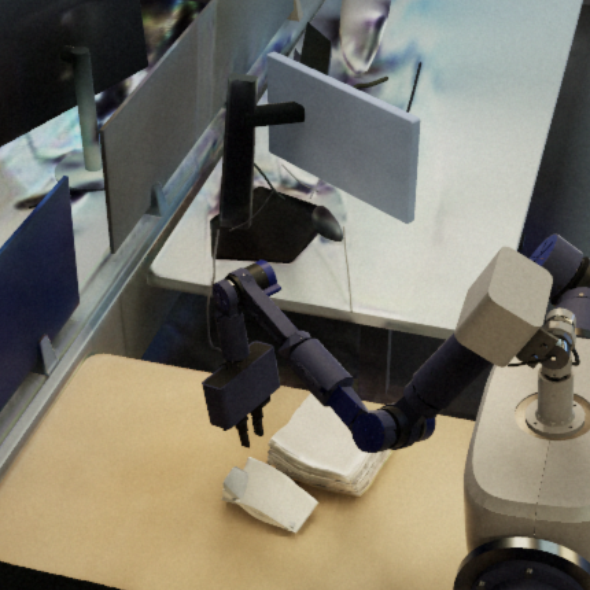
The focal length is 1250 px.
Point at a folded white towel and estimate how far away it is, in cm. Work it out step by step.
Pixel: (272, 490)
Edges: (228, 473), (309, 515)
Size in pixels = sqrt((309 - 228)^2 + (515 - 473)^2) = 91 px
Real size ≈ 16.1 cm
Distance from the camera = focal length * real size / size in pixels = 1250 * 16.1 / 91 = 221.2 cm
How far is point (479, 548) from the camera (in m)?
1.33
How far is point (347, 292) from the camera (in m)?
2.67
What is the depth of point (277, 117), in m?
2.68
